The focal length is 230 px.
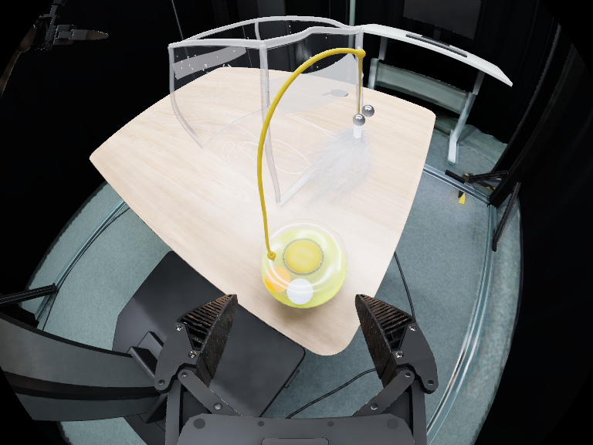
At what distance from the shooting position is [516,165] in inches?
32.42

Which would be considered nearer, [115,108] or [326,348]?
[326,348]

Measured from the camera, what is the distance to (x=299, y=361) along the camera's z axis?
0.522 meters

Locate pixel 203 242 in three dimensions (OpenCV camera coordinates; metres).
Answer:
(-0.124, 0.026, 0.284)

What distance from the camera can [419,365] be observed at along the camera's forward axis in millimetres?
87

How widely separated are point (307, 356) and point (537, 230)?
143.1 cm

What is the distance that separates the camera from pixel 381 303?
0.145 meters

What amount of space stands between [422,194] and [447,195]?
0.608 ft

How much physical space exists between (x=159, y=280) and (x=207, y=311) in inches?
26.75

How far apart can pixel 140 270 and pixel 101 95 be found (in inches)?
50.39

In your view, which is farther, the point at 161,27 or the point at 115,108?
the point at 115,108

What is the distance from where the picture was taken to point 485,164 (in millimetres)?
1351

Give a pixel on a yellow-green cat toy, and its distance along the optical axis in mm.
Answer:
(303, 253), 204 mm

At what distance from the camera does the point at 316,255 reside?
20.5 cm

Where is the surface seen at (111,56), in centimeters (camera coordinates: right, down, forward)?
(-128.4, -115.0, 89.1)

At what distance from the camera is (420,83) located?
1302mm

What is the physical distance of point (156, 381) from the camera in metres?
0.075
